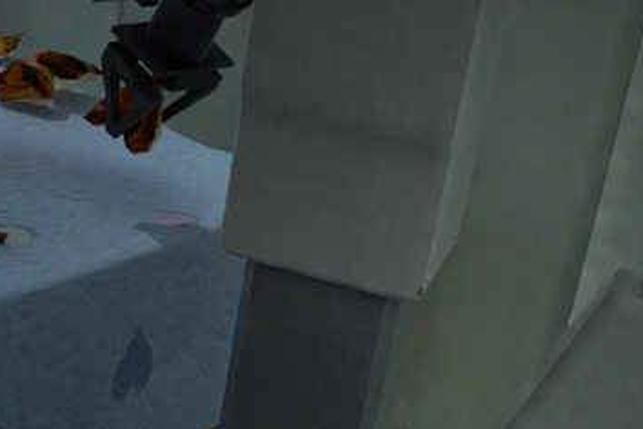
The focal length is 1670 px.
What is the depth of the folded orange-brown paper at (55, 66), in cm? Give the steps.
Actual span: about 6.9 cm
Edges: (34, 57), (88, 81)
Span in pixels = sqrt((88 - 34)^2 + (81 - 57)^2) = 59 px
Depth = focal length * actual span / span in pixels = 1670 * 6.9 / 59 = 195.3 cm
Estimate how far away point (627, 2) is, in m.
2.00
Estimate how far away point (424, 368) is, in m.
2.29
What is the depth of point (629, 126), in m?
2.04
